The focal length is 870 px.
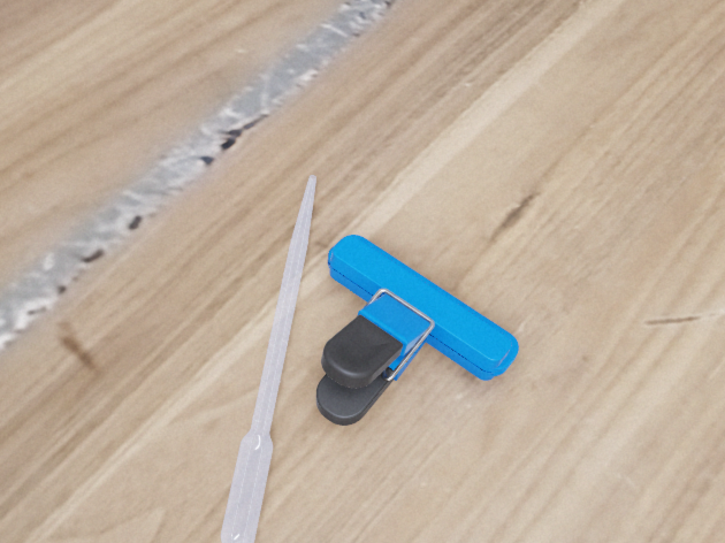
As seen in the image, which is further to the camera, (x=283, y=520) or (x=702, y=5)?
(x=702, y=5)

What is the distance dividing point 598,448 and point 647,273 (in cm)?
7.6

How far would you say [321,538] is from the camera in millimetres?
291

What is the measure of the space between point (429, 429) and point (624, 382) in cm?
7.4

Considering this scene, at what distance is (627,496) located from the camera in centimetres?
29.9

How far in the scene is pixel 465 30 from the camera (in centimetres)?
40.7

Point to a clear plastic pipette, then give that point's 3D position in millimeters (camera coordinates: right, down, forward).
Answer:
(253, 490), at (-36, 73, 288)

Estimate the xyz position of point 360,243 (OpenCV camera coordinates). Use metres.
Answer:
(-0.001, -0.011, 0.334)

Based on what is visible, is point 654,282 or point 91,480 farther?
point 654,282

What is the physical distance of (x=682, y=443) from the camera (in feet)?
1.011

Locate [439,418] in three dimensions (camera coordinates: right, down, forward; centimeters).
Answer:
(2.7, 5.3, 31.3)

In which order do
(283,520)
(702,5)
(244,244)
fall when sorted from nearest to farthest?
(283,520) < (244,244) < (702,5)

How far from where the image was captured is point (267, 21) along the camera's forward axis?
0.410 m

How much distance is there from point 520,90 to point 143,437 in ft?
0.717

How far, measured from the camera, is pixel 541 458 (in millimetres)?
305

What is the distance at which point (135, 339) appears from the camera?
1.076 feet

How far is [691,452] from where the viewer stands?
1.005 feet

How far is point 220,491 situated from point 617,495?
0.136 metres
